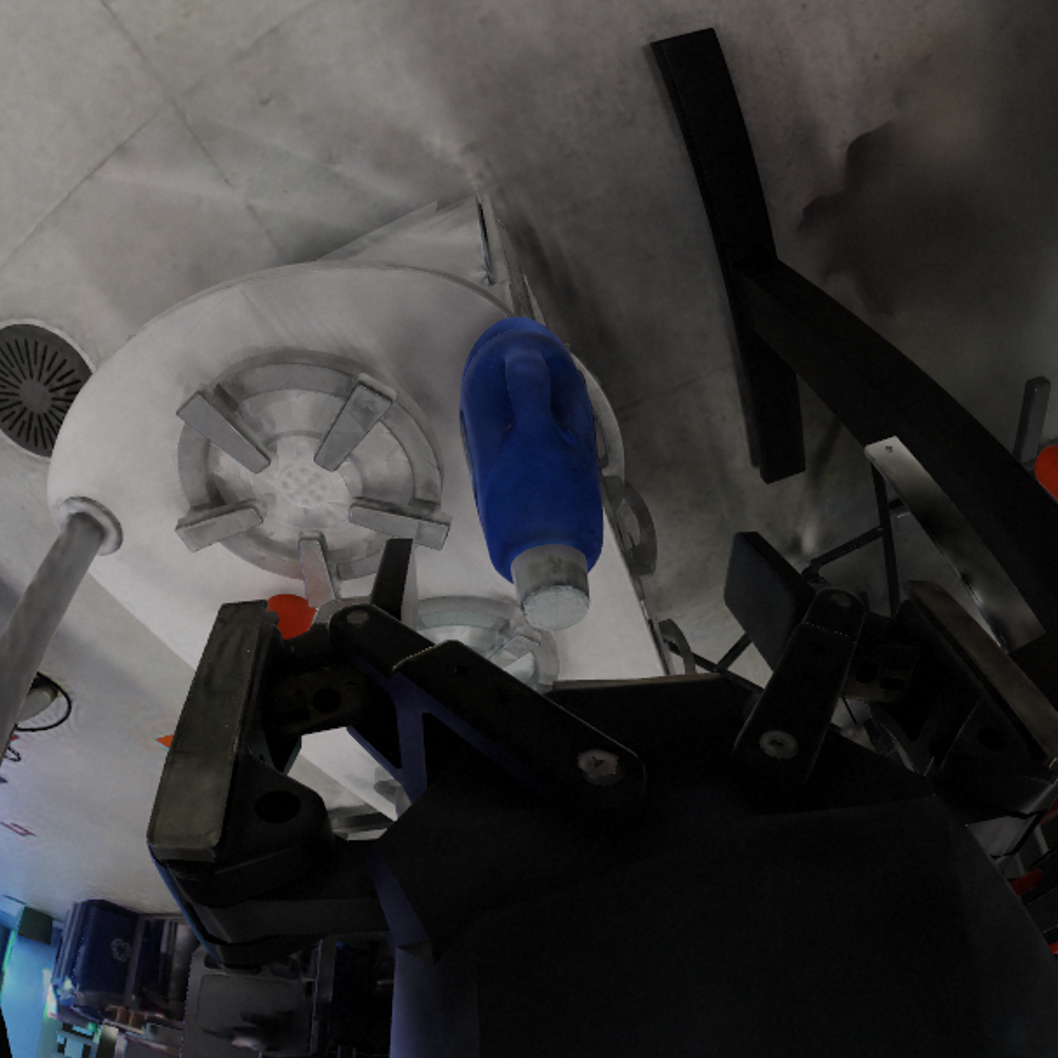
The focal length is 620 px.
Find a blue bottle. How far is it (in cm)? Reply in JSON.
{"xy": [544, 413], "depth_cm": 18.8}
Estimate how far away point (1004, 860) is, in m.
0.066
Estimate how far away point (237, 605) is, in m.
0.111
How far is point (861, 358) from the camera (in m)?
0.410
